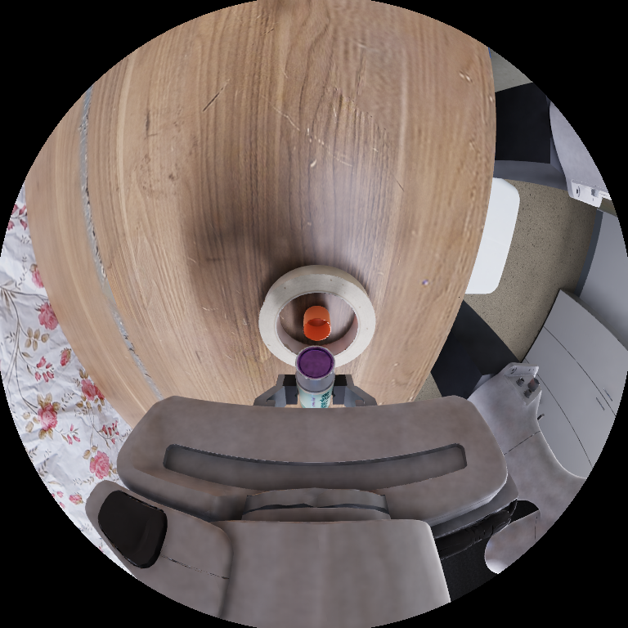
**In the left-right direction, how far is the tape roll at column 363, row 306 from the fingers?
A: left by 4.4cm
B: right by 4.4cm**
B: right by 4.4cm

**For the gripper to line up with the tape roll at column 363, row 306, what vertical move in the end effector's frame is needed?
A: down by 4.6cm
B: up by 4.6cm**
B: up by 4.6cm

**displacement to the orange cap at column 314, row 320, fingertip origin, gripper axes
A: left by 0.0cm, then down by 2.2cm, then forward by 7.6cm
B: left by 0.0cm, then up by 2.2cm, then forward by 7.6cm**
B: left by 0.0cm, then up by 2.2cm, then forward by 7.6cm

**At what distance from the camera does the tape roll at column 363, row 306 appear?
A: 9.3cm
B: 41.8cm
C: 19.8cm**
C: 19.8cm

